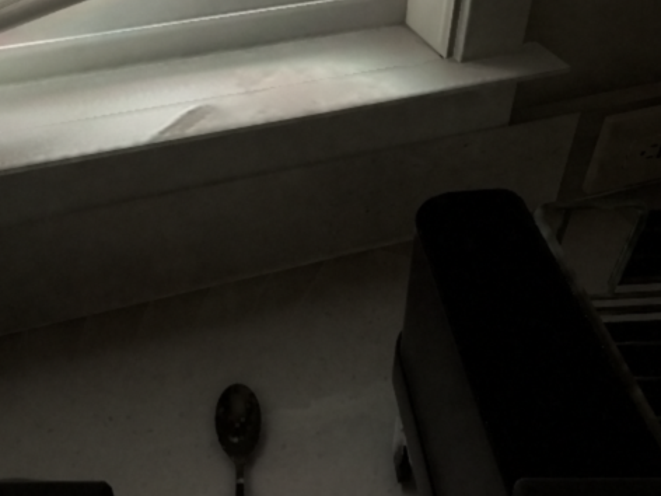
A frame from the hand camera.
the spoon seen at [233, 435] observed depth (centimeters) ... 47
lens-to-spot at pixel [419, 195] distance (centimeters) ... 59
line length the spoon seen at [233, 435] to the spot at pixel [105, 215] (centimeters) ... 18
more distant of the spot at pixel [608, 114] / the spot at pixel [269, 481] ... spot at pixel [608, 114]
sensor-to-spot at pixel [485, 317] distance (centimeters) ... 42
